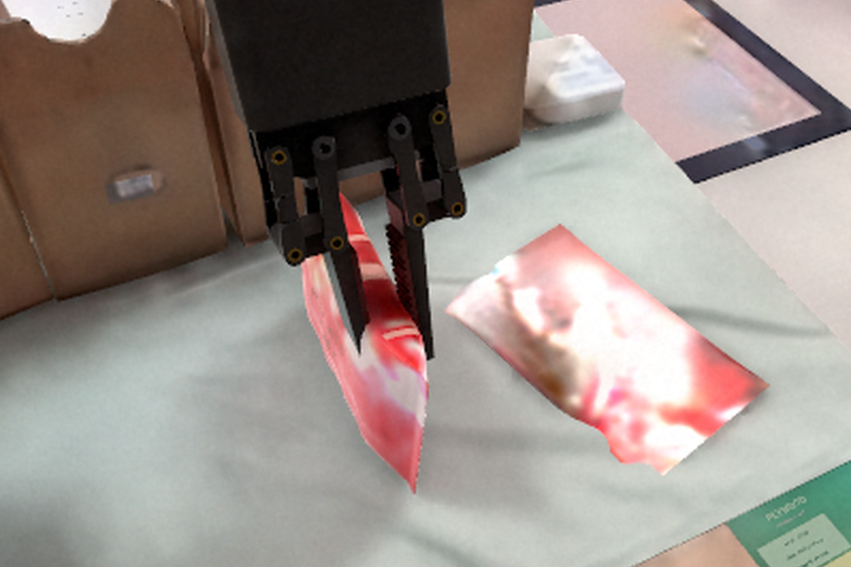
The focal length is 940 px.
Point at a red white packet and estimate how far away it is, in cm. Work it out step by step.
Position in the image: (555, 297)
Endpoints: (495, 264), (710, 435)
Size in the image = sqrt((710 - 495)^2 + (435 - 264)^2) = 275 px
Physical size ≈ 18.1 cm
Depth = focal length * physical size / size in the image = 940 * 18.1 / 275 = 61.9 cm
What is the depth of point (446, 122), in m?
0.43
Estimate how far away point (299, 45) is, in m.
0.38
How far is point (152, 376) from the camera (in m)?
0.56
